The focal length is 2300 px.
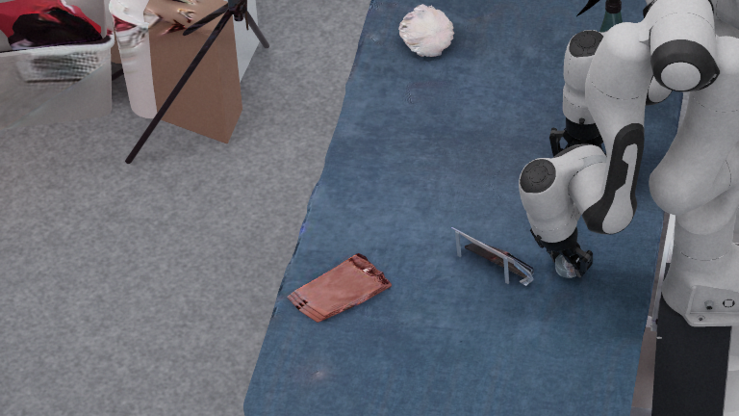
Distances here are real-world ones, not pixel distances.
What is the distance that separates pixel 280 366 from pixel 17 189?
167.3 centimetres

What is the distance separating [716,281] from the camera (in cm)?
434.5

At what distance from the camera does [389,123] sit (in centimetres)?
483.7

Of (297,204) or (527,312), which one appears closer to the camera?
(527,312)

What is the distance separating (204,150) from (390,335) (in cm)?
161.6

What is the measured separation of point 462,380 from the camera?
4.31 m

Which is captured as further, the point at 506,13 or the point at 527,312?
the point at 506,13

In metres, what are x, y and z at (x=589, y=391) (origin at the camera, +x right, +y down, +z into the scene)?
(0.409, 0.341, 4.281)

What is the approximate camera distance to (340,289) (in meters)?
4.48

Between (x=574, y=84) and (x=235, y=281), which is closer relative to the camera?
(x=574, y=84)

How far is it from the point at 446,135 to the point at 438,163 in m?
0.09

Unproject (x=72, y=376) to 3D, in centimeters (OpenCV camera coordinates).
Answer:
(-69.1, 39.1, 536.2)

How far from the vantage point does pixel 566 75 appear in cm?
445.2

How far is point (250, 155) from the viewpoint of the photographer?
231.54 inches

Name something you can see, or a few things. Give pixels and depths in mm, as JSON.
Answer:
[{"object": "reddish folded cloth", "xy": [354, 273], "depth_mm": 4507}, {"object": "stand", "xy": [503, 255], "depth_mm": 4444}]

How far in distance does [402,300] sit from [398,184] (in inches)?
12.93

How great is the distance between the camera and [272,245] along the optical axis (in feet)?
18.52

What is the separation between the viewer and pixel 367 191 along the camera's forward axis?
15.396 feet
